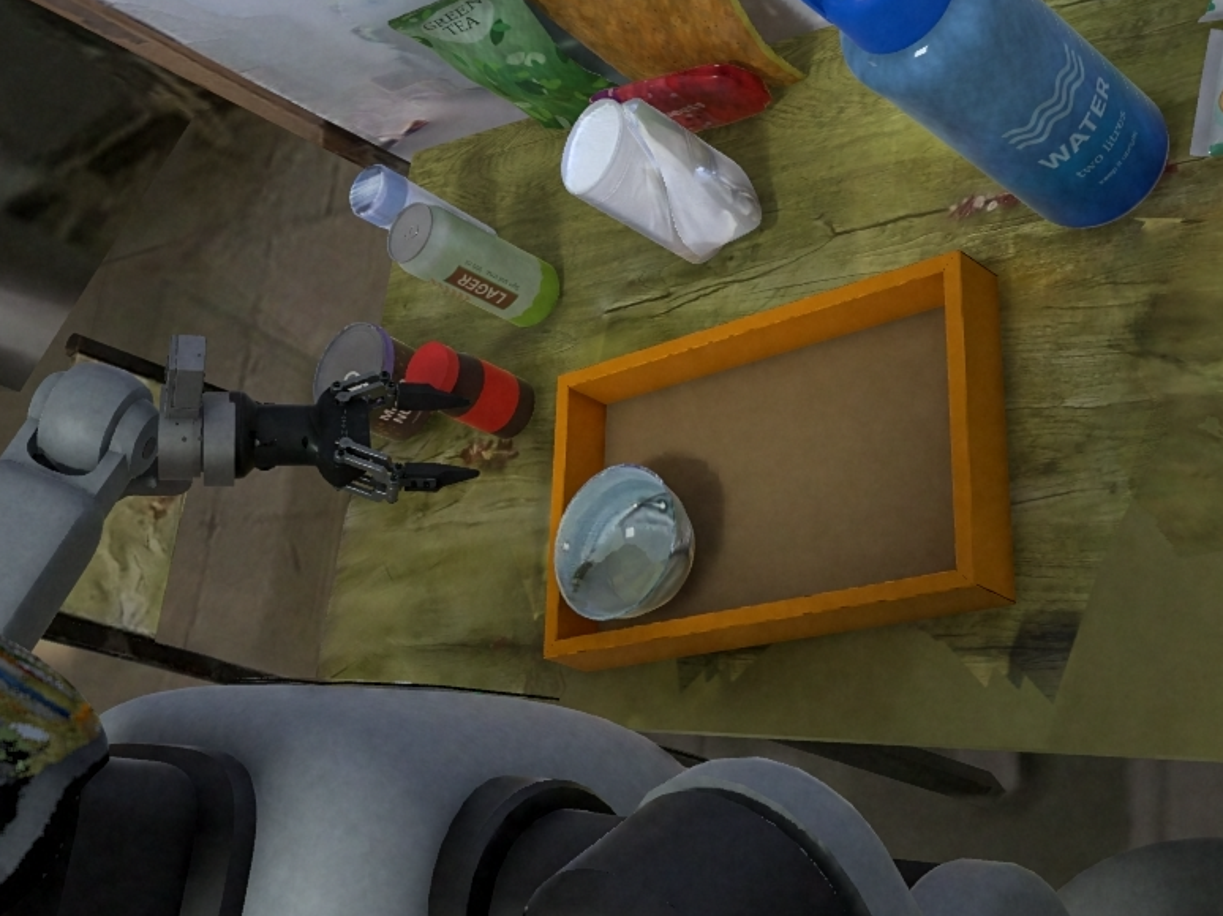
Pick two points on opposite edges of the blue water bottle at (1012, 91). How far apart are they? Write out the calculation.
Physical span: about 10.1 cm
Endpoints: (960, 154), (1068, 25)
Span in the image = sqrt((1068 - 960)^2 + (154 - 25)^2) = 168 px
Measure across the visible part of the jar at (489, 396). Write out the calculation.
Physical span: about 5.6 cm
Endpoints: (476, 427), (501, 369)
Span in the image = sqrt((501 - 476)^2 + (427 - 369)^2) = 63 px
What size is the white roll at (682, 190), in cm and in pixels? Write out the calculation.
Physical span: about 16.5 cm
Endpoints: (573, 127), (750, 230)
Span in the image = sqrt((750 - 573)^2 + (230 - 127)^2) = 205 px
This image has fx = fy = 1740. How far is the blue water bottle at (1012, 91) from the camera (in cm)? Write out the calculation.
Depth = focal length * physical span / span in the image = 1740 * 10.1 / 168 = 104.6 cm
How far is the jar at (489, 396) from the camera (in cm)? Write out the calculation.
Depth = focal length * physical span / span in the image = 1740 * 5.6 / 63 = 154.7 cm
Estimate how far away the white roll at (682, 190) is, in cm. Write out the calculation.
Depth = focal length * physical span / span in the image = 1740 * 16.5 / 205 = 140.0 cm
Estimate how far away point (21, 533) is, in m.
1.27
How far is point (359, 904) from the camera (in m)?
0.62
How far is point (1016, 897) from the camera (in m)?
0.89
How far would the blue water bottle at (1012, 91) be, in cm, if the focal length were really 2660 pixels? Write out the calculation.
Depth = focal length * physical span / span in the image = 2660 * 10.1 / 168 = 159.9 cm
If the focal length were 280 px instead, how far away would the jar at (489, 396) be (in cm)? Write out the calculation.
Depth = focal length * physical span / span in the image = 280 * 5.6 / 63 = 24.9 cm
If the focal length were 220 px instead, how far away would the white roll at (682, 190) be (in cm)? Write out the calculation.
Depth = focal length * physical span / span in the image = 220 * 16.5 / 205 = 17.7 cm
